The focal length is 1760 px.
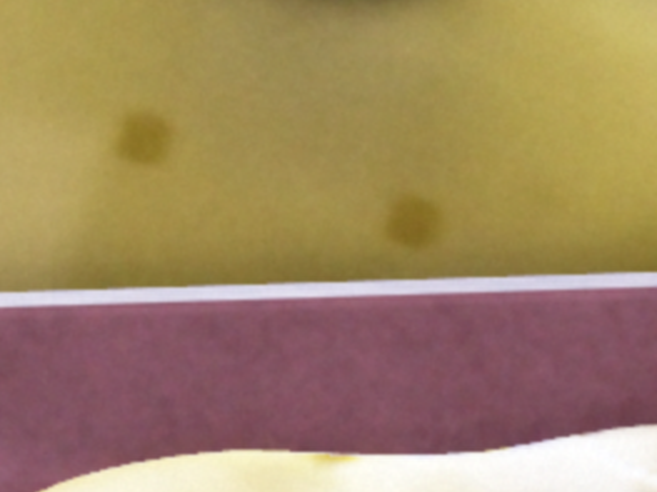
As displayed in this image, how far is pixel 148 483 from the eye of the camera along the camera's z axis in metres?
0.129

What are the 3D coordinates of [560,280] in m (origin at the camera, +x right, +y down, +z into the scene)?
(0.018, 0.003, 0.138)

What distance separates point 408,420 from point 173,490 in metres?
0.018

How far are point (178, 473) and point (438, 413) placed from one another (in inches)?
0.78

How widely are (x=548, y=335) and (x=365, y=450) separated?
0.016m

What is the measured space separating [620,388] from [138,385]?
3.6 cm

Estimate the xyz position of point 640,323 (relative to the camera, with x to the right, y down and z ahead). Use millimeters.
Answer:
(23, 6, 131)

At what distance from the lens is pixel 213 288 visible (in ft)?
0.461

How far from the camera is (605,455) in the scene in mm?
128

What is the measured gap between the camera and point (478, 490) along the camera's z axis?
0.421ft

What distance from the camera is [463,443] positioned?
0.432ft

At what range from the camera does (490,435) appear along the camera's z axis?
0.132 meters

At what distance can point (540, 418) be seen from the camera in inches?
5.18

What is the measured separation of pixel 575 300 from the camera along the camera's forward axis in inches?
5.16

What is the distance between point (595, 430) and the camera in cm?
13.2

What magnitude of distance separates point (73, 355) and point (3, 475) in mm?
10

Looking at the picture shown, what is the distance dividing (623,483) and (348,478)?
2.0 centimetres

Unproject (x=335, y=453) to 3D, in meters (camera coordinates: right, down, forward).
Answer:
(0.001, 0.015, 0.132)
